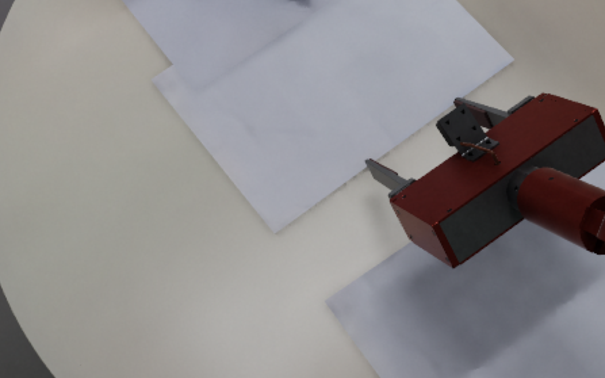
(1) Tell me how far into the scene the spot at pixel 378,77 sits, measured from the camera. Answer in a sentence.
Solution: In this image, the depth of the spot at pixel 378,77 is roughly 110.1cm.
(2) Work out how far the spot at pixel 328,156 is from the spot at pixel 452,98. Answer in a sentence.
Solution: Measured point to point, the spot at pixel 328,156 and the spot at pixel 452,98 are 13.4cm apart.
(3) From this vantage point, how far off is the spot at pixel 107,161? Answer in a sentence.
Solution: As far as I can tell, the spot at pixel 107,161 is 108.4cm from the camera.
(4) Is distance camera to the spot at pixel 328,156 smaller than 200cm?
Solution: Yes
